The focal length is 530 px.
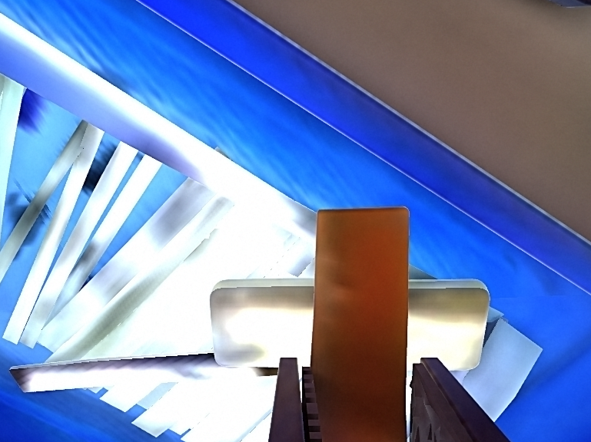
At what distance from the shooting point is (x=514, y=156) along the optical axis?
149 mm

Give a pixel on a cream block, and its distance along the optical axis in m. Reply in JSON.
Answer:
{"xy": [273, 317], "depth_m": 0.139}

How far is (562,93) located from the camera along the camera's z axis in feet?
0.458

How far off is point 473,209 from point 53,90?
0.307 feet

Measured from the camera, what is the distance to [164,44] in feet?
0.447

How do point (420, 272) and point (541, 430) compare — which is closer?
point (420, 272)

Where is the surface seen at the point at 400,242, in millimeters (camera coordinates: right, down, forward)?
(21, 4, 107)

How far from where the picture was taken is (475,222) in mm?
155

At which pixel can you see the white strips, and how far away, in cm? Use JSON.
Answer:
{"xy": [130, 289], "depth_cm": 15.5}

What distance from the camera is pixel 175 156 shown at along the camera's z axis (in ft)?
0.385

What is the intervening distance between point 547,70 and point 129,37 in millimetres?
108

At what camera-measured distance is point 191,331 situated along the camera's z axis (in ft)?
0.516

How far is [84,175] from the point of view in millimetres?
141

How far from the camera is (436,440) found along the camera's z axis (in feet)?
0.322

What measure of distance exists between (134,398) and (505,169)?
0.138m

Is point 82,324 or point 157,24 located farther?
point 82,324

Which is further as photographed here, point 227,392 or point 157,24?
point 227,392

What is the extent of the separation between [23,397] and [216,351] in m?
0.108

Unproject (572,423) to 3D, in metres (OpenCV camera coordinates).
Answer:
(0.086, 0.063, 0.167)
